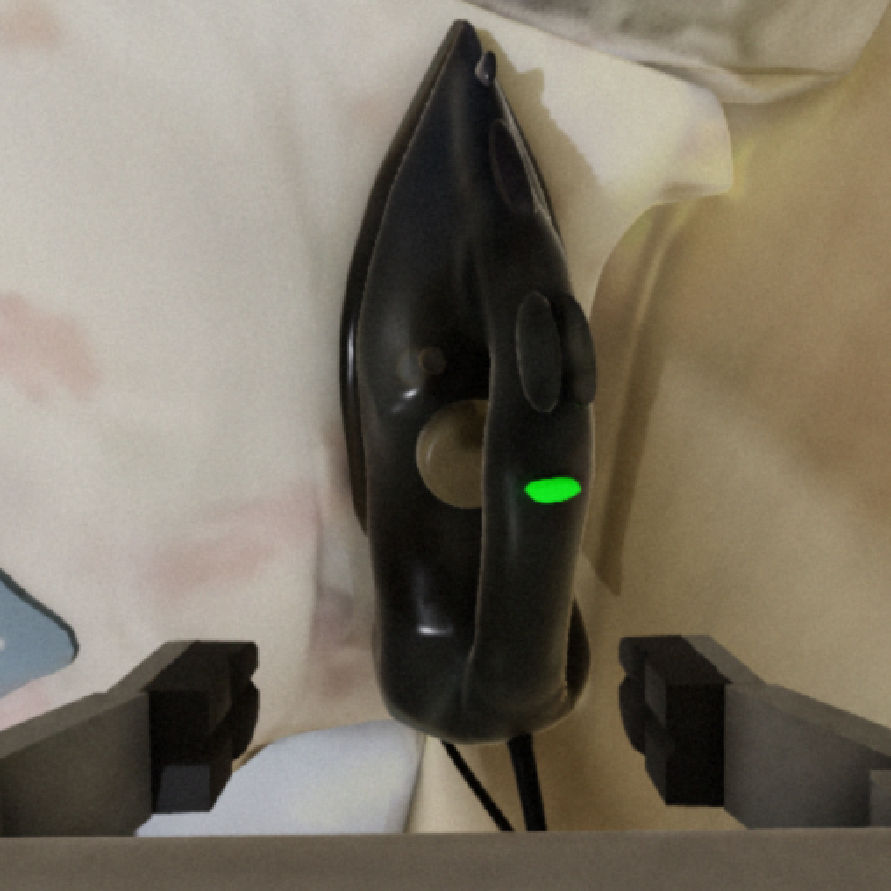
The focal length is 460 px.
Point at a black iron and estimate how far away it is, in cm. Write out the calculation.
Location: (428, 285)
Edges: (468, 23), (468, 745)
Size in pixels = 745 - 23 = 722 px
True size ≈ 27.0 cm
Depth = focal length × true size / size in pixels = 460 × 27.0 / 722 = 17.2 cm
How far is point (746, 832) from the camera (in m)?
0.033
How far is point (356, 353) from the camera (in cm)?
19.0
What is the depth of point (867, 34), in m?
0.167
